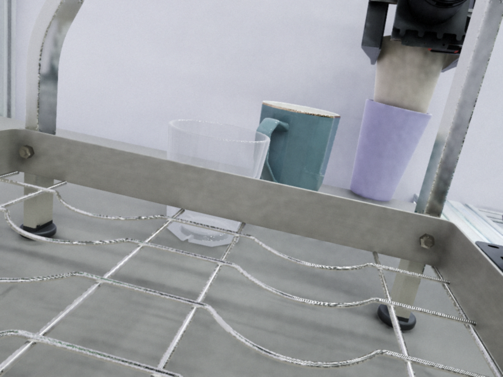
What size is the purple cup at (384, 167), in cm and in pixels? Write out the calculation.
Real size ≈ 12.8 cm
Opposite edges: (376, 200), (399, 108)
Apparent size = √((399 - 376)² + (200 - 108)²) = 95 px
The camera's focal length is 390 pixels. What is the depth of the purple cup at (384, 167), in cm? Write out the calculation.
Depth = focal length × real size / apparent size = 390 × 12.8 / 95 = 52.5 cm
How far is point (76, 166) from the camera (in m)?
0.257
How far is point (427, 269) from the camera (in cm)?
35.2
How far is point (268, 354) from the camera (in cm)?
13.2
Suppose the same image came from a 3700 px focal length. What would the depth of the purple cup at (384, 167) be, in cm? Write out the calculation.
Depth = focal length × real size / apparent size = 3700 × 12.8 / 95 = 498.5 cm
